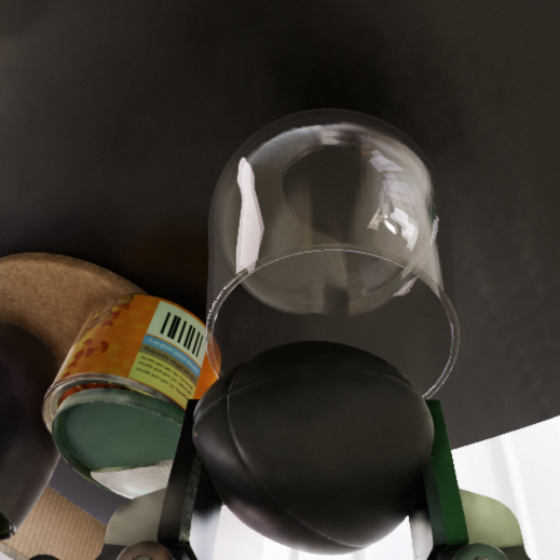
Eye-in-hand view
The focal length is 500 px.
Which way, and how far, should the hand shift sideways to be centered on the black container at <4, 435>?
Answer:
154 mm left, approximately.
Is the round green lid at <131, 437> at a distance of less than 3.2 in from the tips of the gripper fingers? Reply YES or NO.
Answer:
NO.
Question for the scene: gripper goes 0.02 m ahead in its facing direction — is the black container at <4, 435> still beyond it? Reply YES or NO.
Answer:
YES.
